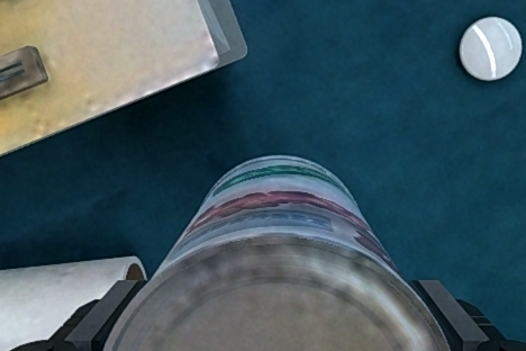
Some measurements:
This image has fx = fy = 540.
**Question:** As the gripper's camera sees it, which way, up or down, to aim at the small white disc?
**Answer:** That's a move up.

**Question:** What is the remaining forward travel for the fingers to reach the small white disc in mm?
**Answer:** Approximately 134 mm.

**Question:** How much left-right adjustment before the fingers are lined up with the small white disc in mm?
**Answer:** Just about 101 mm right.

